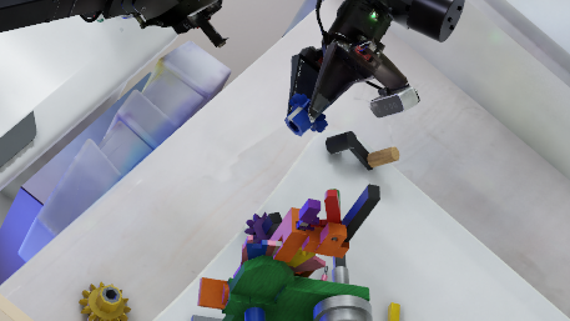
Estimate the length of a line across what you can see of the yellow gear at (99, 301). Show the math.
True size ≈ 5.5 cm
Opposite edges: (78, 301), (127, 301)
Apparent size = 127 - 78 = 49 px
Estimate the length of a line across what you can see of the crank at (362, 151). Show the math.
True size ≈ 8.1 cm
Opposite edges: (326, 139), (392, 162)
Apparent size = √((392 - 326)² + (162 - 139)²) = 70 px
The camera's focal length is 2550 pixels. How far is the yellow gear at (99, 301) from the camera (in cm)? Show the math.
Distance = focal length · true size / apparent size = 2550 · 5.5 / 49 = 286.2 cm
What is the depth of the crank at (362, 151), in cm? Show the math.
Distance = focal length · true size / apparent size = 2550 · 8.1 / 70 = 295.1 cm
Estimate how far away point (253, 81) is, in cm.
306.9
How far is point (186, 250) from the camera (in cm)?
289.0
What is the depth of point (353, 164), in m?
2.976
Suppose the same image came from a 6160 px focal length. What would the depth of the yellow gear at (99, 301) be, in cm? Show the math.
Distance = focal length · true size / apparent size = 6160 · 5.5 / 49 = 691.4 cm
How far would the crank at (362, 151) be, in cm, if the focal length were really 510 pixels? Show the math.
Distance = focal length · true size / apparent size = 510 · 8.1 / 70 = 59.0 cm
